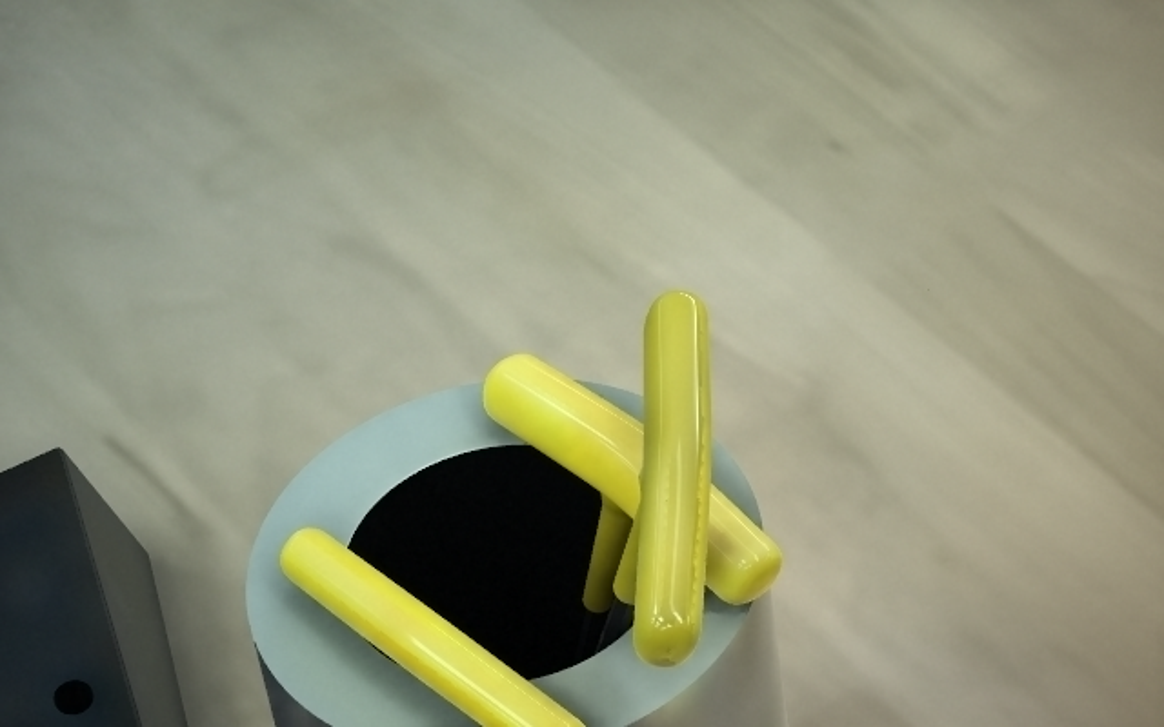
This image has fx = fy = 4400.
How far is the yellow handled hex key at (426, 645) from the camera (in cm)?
82.5
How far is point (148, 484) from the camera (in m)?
1.100
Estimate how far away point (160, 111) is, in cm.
120.3
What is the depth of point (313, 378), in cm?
112.0
